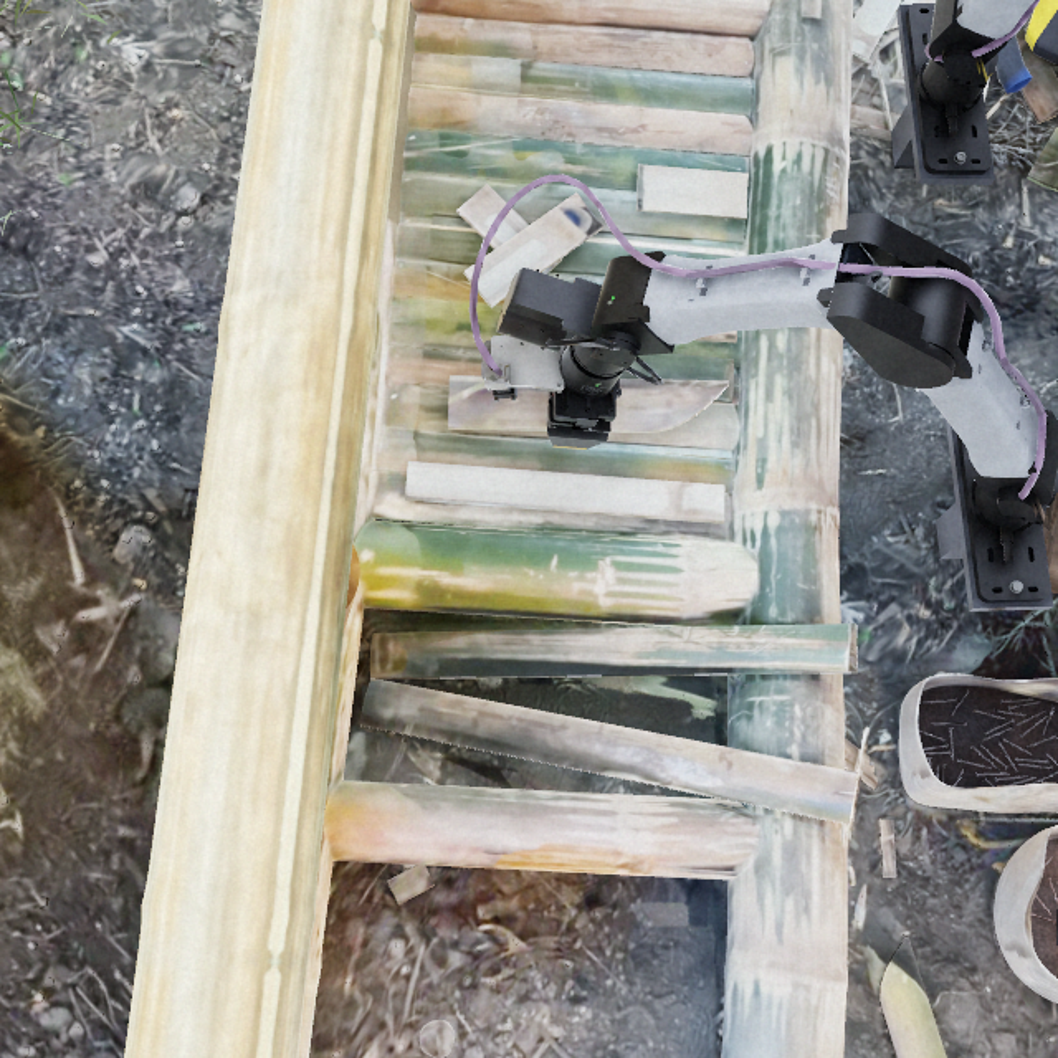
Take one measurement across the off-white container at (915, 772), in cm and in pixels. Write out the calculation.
Physical size ≈ 13.9 cm
Opposite edges: (978, 676), (978, 811)
Apparent size = 811 - 676 = 135 px
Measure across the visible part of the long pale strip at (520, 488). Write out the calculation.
Physical size ≈ 31.8 cm
Opposite edges: (406, 480), (723, 504)
Apparent size = √((723 - 406)² + (504 - 480)²) = 318 px
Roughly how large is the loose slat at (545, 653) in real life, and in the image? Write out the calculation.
Physical size ≈ 48.3 cm
Opposite edges: (370, 657), (856, 648)
Apparent size = √((856 - 370)² + (657 - 648)²) = 486 px
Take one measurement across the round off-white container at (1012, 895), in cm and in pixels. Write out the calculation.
Physical size ≈ 13.8 cm
Opposite edges: (1025, 841), (1025, 985)
Apparent size = 985 - 841 = 144 px
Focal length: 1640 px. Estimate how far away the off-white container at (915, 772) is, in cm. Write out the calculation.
Distance = focal length × physical size / apparent size = 1640 × 13.9 / 135 = 168.9 cm
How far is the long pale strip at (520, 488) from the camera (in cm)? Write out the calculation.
Distance = focal length × physical size / apparent size = 1640 × 31.8 / 318 = 164.0 cm
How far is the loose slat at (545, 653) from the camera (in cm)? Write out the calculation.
Distance = focal length × physical size / apparent size = 1640 × 48.3 / 486 = 163.0 cm
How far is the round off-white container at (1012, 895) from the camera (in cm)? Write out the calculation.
Distance = focal length × physical size / apparent size = 1640 × 13.8 / 144 = 157.2 cm
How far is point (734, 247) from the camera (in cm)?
173.9
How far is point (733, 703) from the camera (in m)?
1.603
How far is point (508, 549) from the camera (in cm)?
160.1
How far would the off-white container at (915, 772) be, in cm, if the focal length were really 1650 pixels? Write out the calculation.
Distance = focal length × physical size / apparent size = 1650 × 13.9 / 135 = 169.9 cm
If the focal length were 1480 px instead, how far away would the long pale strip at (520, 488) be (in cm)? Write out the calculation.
Distance = focal length × physical size / apparent size = 1480 × 31.8 / 318 = 148.0 cm
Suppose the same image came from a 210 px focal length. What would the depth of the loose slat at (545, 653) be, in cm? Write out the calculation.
Distance = focal length × physical size / apparent size = 210 × 48.3 / 486 = 20.9 cm
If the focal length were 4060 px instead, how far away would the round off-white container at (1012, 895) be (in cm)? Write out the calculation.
Distance = focal length × physical size / apparent size = 4060 × 13.8 / 144 = 389.1 cm
